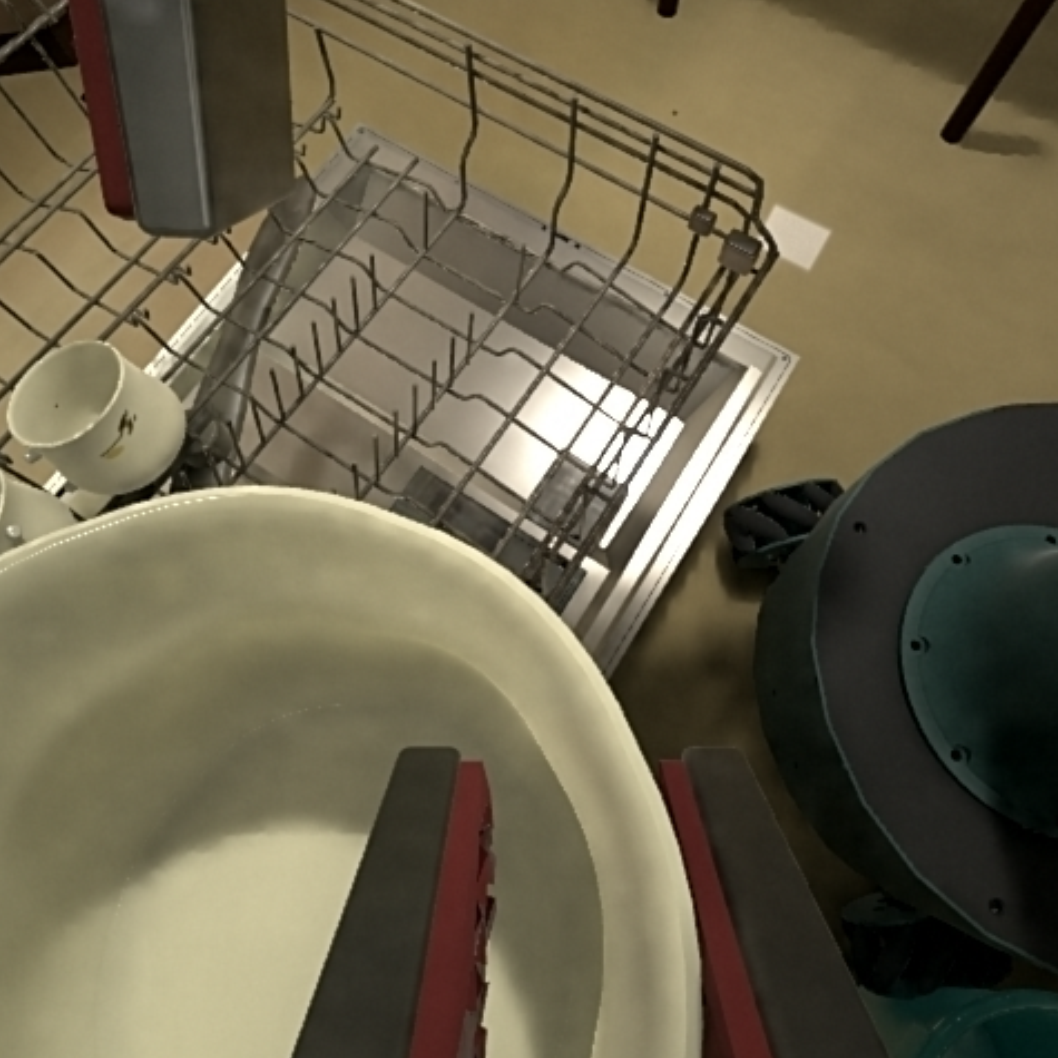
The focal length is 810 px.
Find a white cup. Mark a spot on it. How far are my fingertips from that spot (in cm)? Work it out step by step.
Where the fingertips would meet: pixel (570, 840), depth ~ 7.2 cm
White cup: pixel (125, 428), depth ~ 42.1 cm
Forward = object depth - fingertip depth = 42.1 - 7.2 = 34.9 cm
Right of the fingertips ~ -21.9 cm
Down from the fingertips ~ -4.0 cm
Straight-line distance = sqrt(forward**2 + right**2 + down**2) = sqrt(34.9**2 + (-21.9)**2 + (-4.0)**2) = 41.4 cm
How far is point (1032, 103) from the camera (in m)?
1.230
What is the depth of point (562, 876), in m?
0.102
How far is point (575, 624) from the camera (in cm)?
78.1
